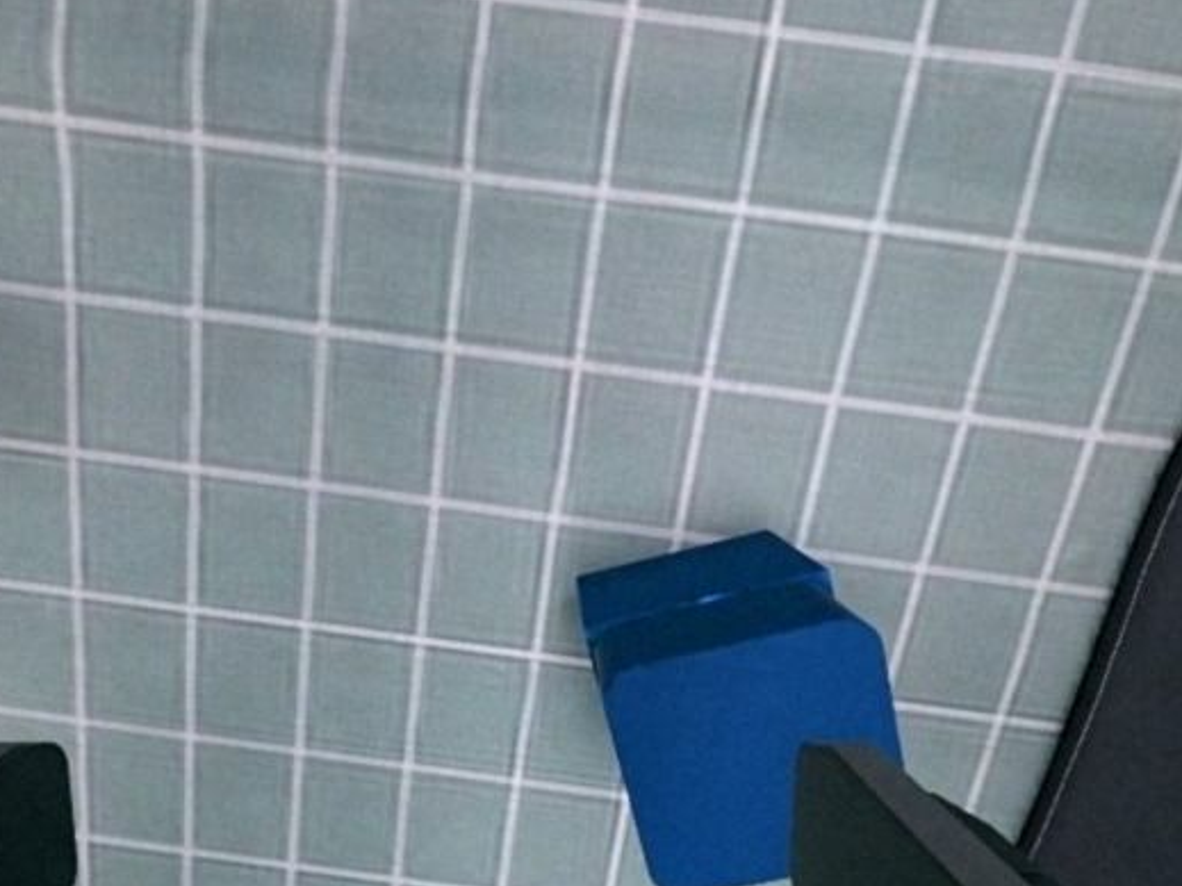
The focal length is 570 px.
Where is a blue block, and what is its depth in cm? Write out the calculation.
Location: (691, 716)
Edge pixels: (612, 744), (888, 675)
Size in pixels = sqrt((888 - 612)^2 + (744 - 675)^2) = 284 px
Real size: about 6.0 cm
Distance = focal length * real size / size in pixels = 570 * 6.0 / 284 = 12.0 cm
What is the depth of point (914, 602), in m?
0.181
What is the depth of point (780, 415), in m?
0.171
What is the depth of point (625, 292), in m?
0.166
